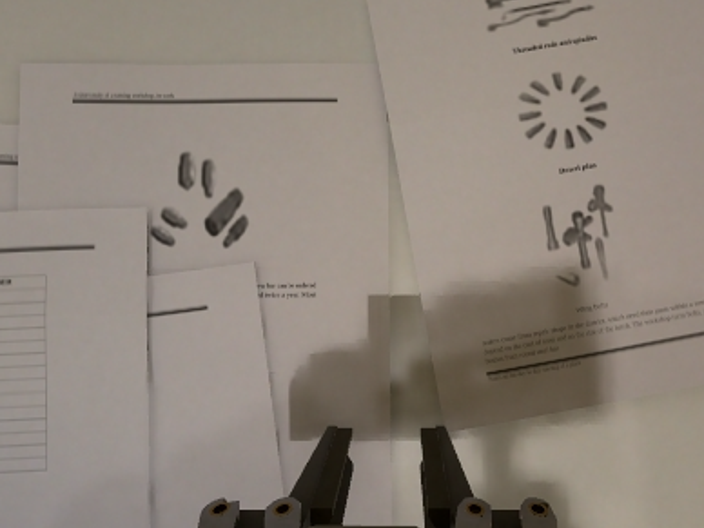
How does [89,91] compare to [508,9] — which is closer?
[508,9]

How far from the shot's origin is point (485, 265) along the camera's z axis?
20.6cm

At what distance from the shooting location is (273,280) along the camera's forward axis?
222 mm

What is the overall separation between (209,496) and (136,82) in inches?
9.40

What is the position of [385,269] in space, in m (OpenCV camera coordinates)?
(0.022, 0.004, 0.214)

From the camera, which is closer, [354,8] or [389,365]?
[389,365]

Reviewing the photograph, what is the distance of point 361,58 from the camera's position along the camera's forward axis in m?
0.227

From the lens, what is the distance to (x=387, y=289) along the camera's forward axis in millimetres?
213

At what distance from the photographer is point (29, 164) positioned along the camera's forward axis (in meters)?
0.244

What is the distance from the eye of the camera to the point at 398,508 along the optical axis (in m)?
0.204

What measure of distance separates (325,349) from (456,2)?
0.709ft

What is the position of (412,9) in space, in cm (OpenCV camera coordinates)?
(3.9, -14.7, 22.3)

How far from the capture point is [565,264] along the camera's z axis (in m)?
0.200

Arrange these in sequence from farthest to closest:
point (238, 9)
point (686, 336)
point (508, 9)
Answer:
point (238, 9) → point (508, 9) → point (686, 336)

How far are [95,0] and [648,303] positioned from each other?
0.370 metres

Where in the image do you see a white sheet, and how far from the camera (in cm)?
(102,131), 24.1 cm

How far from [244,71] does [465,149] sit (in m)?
0.137

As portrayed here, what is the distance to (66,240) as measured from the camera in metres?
0.235
